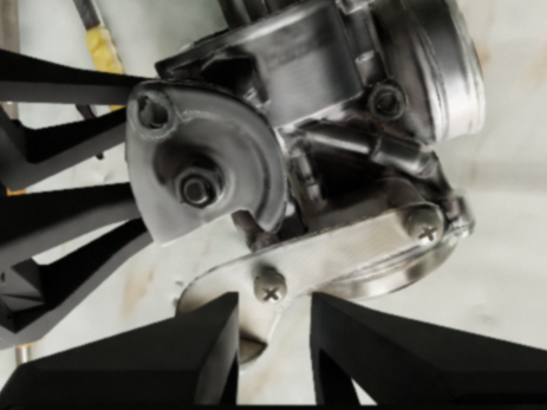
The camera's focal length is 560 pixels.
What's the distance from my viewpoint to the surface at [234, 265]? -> Approx. 14.5 cm
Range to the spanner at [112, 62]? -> Approx. 23.2 cm
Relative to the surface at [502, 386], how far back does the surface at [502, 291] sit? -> Approx. 16.6 cm
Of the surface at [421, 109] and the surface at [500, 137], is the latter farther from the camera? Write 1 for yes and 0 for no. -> 1
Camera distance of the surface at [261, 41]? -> Approx. 14.1 cm
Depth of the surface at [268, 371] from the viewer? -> Approx. 25.9 cm
